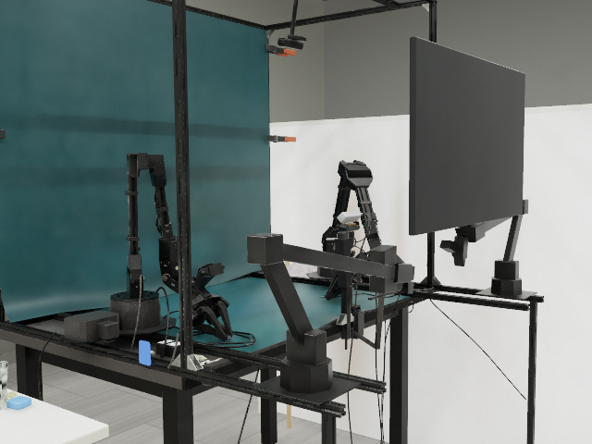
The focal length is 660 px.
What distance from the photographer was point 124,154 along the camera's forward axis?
2.155m

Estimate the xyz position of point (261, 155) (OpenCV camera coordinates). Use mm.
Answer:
(-143, -273, 2714)

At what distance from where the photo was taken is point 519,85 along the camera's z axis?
1.907 m

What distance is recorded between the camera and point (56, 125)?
195.2 centimetres

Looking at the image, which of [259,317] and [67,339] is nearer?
[67,339]

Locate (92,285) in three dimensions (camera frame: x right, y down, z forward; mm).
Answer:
(-640, 199, 2068)

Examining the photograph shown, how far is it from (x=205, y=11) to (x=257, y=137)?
1.751 ft

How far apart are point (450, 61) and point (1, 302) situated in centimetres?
136.2

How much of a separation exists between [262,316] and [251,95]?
105.6 centimetres

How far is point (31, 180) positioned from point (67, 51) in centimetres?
40.7

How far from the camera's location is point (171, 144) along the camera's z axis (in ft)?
7.603

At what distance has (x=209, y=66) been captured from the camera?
245.1cm

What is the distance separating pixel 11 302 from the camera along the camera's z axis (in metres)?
1.848

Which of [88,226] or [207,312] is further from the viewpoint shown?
[88,226]

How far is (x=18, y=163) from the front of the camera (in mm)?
1859

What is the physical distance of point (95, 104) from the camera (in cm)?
205.8

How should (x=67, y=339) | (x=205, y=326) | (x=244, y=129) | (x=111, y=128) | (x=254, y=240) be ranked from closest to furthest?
(x=254, y=240), (x=67, y=339), (x=205, y=326), (x=111, y=128), (x=244, y=129)
